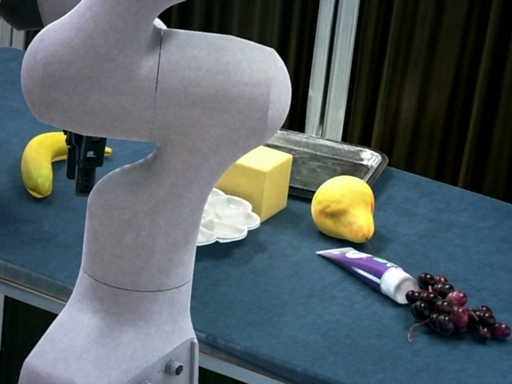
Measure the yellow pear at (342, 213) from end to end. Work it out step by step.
Real size ≈ 7.5 cm
Endpoints: (342, 175), (343, 238)
Size in the image = sqrt((343 - 342)^2 + (238 - 175)^2) = 63 px
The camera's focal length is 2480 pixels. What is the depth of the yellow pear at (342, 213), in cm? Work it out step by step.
Distance = focal length * real size / size in the image = 2480 * 7.5 / 63 = 295.2 cm
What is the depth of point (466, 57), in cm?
326.8
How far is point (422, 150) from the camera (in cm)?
332.4
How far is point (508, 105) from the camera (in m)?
3.28
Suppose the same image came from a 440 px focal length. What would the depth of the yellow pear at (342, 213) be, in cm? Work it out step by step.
Distance = focal length * real size / size in the image = 440 * 7.5 / 63 = 52.4 cm
